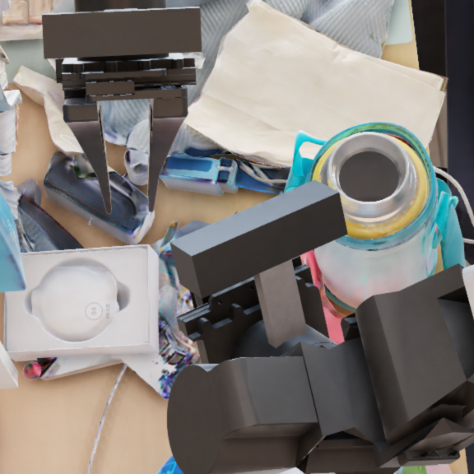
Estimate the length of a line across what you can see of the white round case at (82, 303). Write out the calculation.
Physical size ≈ 6.1 cm
Opposite edges: (32, 306), (116, 301)
Apparent size = √((116 − 32)² + (306 − 301)²) = 84 px
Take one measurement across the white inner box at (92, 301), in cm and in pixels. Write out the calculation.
Physical size ≈ 11.0 cm
Opposite edges: (3, 307), (158, 298)
Apparent size = √((158 − 3)² + (307 − 298)²) = 155 px
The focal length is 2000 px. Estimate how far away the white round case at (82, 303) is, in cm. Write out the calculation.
Distance from the camera = focal length × physical size / apparent size = 2000 × 6.1 / 84 = 145.2 cm
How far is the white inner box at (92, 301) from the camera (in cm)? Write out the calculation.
Distance from the camera = focal length × physical size / apparent size = 2000 × 11.0 / 155 = 141.9 cm
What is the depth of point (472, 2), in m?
1.822
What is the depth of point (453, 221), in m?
1.314
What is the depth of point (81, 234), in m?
1.454
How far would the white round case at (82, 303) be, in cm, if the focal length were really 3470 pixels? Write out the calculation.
Distance from the camera = focal length × physical size / apparent size = 3470 × 6.1 / 84 = 252.0 cm
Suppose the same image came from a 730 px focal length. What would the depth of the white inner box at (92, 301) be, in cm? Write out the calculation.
Distance from the camera = focal length × physical size / apparent size = 730 × 11.0 / 155 = 51.8 cm
